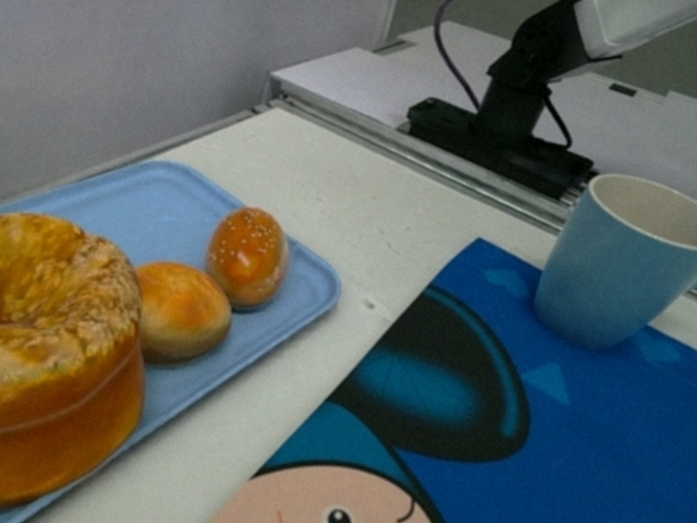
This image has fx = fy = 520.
Operator: Is point [303, 283] or is the oval brown bread @ [247, 281] the farther one from the camera?
a. the oval brown bread @ [247, 281] b. point [303, 283]
Robot: b
Operator: Distance of the light blue mug @ [656, 240] from the lens?
a. 116.3 cm b. 33.5 cm c. 62.4 cm
Robot: b
Operator: If I'm looking through this camera, how far away is point [204, 329]?
a. 118.0 cm b. 28.5 cm c. 58.0 cm d. 239.9 cm
Robot: b
Operator: Distance of point [328, 348] from the lens?
a. 16.1 cm b. 34.4 cm
Robot: b
